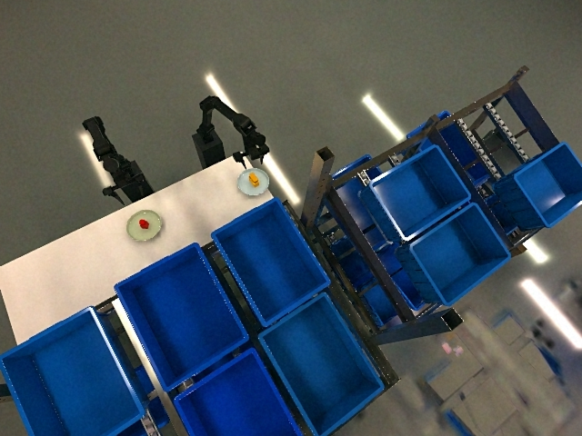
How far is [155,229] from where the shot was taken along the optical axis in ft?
5.838

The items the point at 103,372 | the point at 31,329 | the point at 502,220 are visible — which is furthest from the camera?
the point at 502,220

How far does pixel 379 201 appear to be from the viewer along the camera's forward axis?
55.23 inches

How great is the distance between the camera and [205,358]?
4.866 feet

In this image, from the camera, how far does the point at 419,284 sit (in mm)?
1477

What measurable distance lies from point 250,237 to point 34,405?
41.96 inches

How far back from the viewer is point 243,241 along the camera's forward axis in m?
1.658

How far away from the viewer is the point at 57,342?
141.8 cm

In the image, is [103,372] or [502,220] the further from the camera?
[502,220]

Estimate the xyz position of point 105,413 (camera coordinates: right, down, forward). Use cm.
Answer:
(-76.4, 80.9, 137.1)

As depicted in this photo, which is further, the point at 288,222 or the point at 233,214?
the point at 233,214

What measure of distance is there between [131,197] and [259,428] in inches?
56.59

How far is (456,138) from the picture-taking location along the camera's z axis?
2.118m

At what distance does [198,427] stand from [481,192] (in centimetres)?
207.4

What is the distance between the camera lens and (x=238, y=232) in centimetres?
166.7

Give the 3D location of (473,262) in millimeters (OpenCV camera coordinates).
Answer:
(874, 216, 1594)

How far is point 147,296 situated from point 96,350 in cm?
29.1
